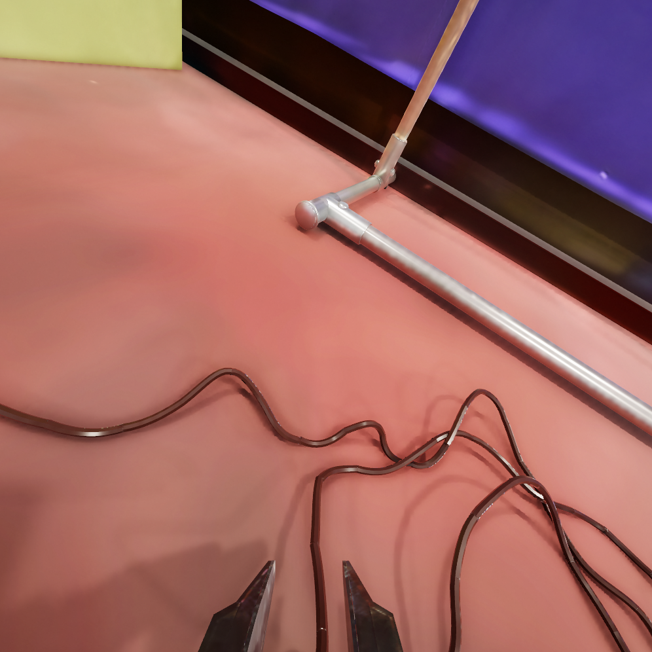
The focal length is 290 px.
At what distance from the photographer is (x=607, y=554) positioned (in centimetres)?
21.9

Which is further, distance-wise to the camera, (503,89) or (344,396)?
(503,89)

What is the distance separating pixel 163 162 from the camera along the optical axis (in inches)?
13.42

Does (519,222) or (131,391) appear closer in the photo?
(131,391)

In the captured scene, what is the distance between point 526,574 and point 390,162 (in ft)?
1.60

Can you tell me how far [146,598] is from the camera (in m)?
0.13

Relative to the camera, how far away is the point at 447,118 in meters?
0.49

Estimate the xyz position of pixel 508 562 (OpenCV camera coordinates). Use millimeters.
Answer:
(117, 152, 190)

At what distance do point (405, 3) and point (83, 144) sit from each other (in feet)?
1.44

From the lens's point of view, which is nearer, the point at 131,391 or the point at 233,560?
the point at 233,560

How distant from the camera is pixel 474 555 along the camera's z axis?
0.19m

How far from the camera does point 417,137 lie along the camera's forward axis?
52.5cm

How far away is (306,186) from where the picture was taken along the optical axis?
0.43 m

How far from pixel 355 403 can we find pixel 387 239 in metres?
0.21

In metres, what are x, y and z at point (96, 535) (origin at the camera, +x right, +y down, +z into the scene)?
(-0.105, 0.095, 0.133)

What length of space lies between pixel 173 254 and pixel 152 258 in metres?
0.02

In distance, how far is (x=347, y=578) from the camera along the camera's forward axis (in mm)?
103
